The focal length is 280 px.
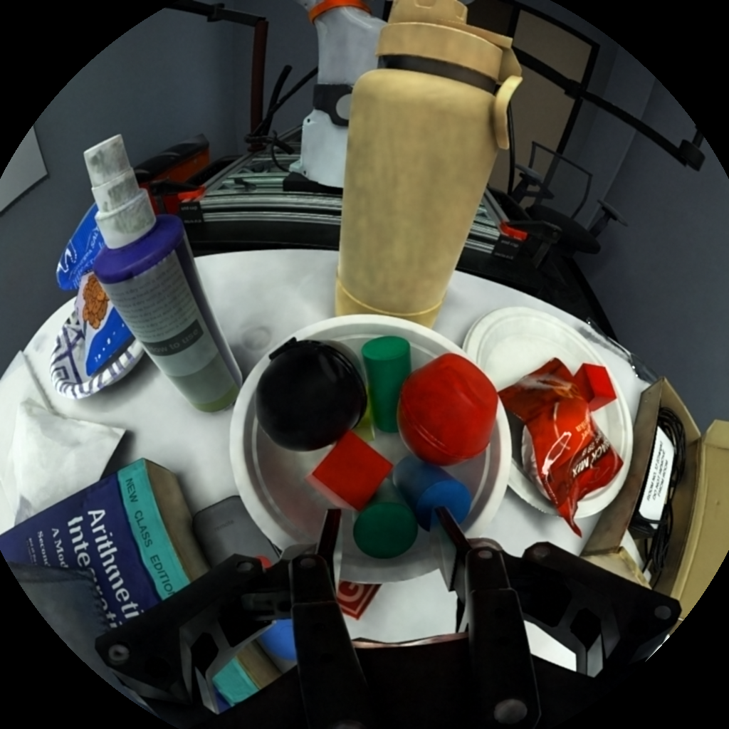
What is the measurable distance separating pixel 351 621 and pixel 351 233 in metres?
0.25

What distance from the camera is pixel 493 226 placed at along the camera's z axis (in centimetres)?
34.0

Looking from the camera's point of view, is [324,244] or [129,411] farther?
[324,244]

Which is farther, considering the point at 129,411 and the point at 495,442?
the point at 129,411

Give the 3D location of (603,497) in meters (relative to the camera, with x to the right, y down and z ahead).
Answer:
(0.203, 0.113, 0.159)

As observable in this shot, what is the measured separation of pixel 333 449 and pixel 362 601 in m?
0.09

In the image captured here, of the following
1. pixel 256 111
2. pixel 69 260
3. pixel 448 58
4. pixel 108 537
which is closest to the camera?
pixel 448 58

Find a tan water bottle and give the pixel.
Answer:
[438, 186]

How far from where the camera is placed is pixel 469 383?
0.440ft

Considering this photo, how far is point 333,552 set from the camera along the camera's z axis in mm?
79

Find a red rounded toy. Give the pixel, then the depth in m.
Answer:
(441,426), 0.130 m

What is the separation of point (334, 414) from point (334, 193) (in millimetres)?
326

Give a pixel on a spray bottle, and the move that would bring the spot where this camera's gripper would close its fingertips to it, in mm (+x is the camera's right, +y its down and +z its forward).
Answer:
(136, 282), offset (-106, -108, -27)

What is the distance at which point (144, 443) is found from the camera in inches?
6.69

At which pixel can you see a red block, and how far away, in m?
(353, 465), 0.125 m

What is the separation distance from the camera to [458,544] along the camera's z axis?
8.0 cm

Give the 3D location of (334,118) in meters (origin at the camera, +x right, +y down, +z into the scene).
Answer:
(-0.035, -0.287, 0.240)

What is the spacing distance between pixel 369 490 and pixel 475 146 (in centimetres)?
17.5

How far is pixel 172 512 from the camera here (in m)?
0.13

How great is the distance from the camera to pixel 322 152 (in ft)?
0.94

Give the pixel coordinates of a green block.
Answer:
(386, 532)

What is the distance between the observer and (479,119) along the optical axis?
8.9 cm
